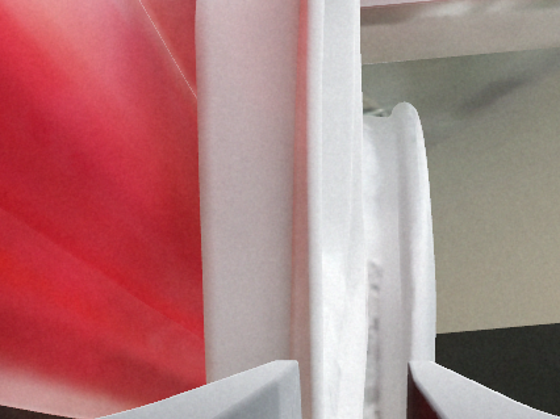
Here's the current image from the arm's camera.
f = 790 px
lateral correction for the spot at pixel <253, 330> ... left 1.6 centimeters
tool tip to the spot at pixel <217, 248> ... 4.1 centimeters
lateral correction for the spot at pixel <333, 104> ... left
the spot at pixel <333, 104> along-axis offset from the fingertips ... 17.4 centimeters
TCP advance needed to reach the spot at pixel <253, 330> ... 2.9 centimeters
